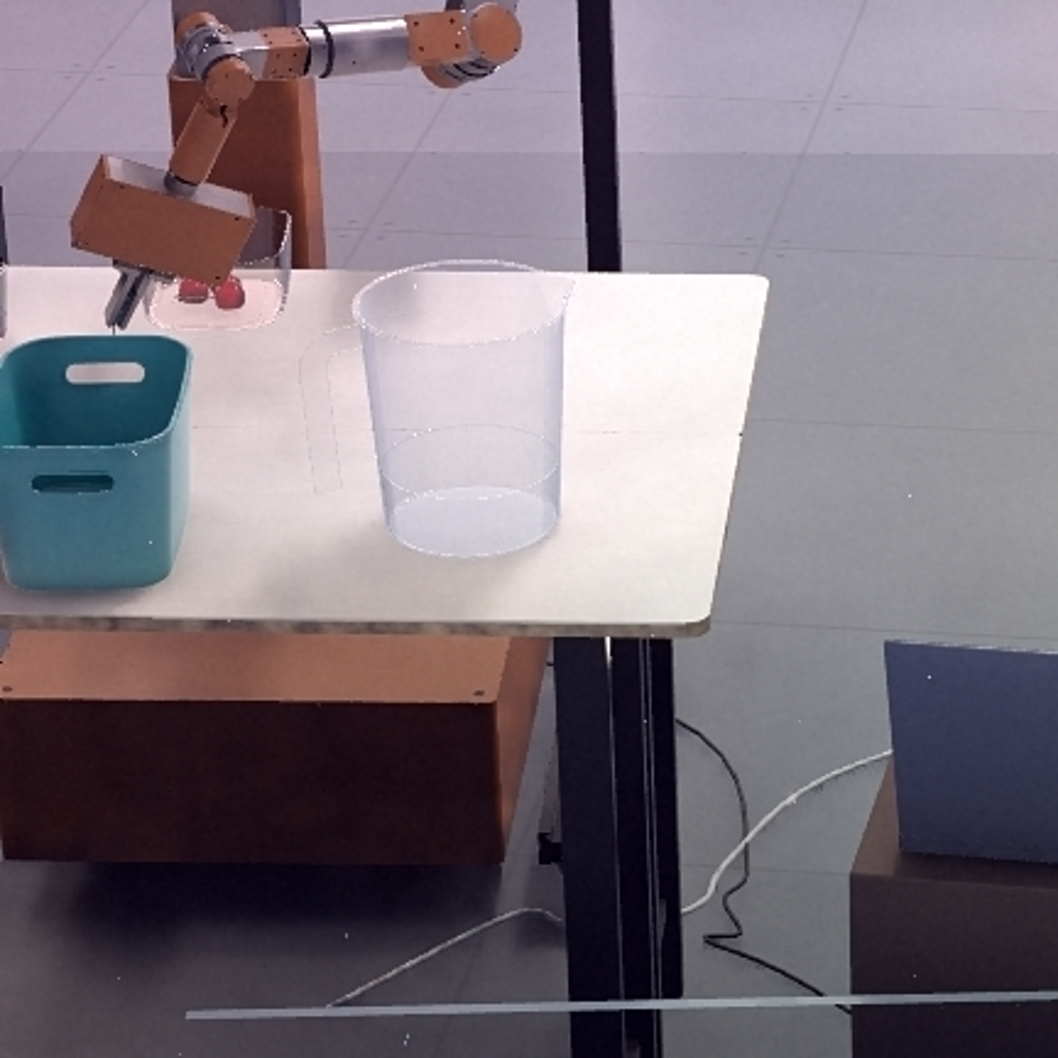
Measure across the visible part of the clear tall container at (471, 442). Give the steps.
Real size ≈ 27.5 cm
Edges: (420, 553), (444, 262)
Size in pixels = sqrt((444 - 420)^2 + (553 - 262)^2) = 292 px
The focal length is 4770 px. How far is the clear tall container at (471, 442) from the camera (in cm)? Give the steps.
Distance = focal length * real size / size in pixels = 4770 * 27.5 / 292 = 449.2 cm
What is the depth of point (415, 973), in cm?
519.3
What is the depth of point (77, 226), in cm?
465.4
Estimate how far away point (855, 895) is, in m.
4.395
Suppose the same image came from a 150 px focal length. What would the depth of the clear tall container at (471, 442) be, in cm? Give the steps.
Distance = focal length * real size / size in pixels = 150 * 27.5 / 292 = 14.1 cm
